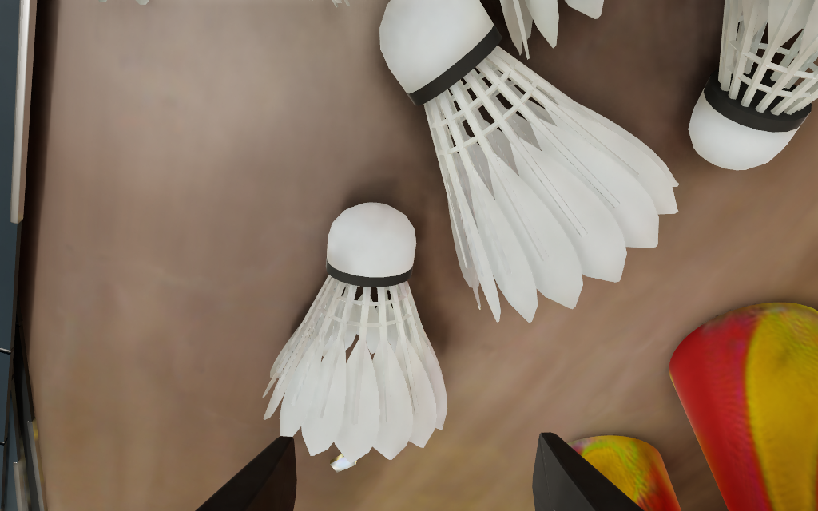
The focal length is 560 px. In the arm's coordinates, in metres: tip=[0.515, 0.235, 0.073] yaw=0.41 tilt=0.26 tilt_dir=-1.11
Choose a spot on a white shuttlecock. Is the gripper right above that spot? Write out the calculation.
White shuttlecock: at (367, 401)
Spot straight below the gripper: (415, 207)
Gap right in the image ≈ -0.014 m
Gap up in the image ≈ -0.044 m
Image right, in the arm's axes = (cos(yaw), sin(yaw)) = (cos(0.41), sin(0.41)) = (0.917, 0.399)
Image up, in the arm's axes = (-sin(yaw), cos(yaw)) = (-0.399, 0.917)
Move = gap right × image right + gap up × image up = -0.014 × (0.917, 0.399) + (-0.044) × (-0.399, 0.917) = (0.005, -0.046) m
New position = tip + move = (0.515, 0.235) + (0.005, -0.046) = (0.520, 0.189) m
Length of the move = √(0.005² + (-0.046)²) = 0.046 m
Lined up (within 0.02 m)? 0.046 ≥ 0.02, so no
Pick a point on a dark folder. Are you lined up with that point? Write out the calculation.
Dark folder: at (12, 504)
Spot straight below the gripper: (415, 207)
Gap right in the image ≈ -0.206 m
Gap up in the image ≈ -0.188 m
Image right, in the arm's axes = (cos(yaw), sin(yaw)) = (cos(0.41), sin(0.41)) = (0.917, 0.399)
Image up, in the arm's axes = (-sin(yaw), cos(yaw)) = (-0.399, 0.917)
Move = gap right × image right + gap up × image up = -0.206 × (0.917, 0.399) + (-0.188) × (-0.399, 0.917) = (-0.114, -0.255) m
New position = tip + move = (0.515, 0.235) + (-0.114, -0.255) = (0.401, -0.020) m
Length of the move = √((-0.114)² + (-0.255)²) = 0.279 m
Lined up (within 0.02 m)? 0.279 ≥ 0.02, so no
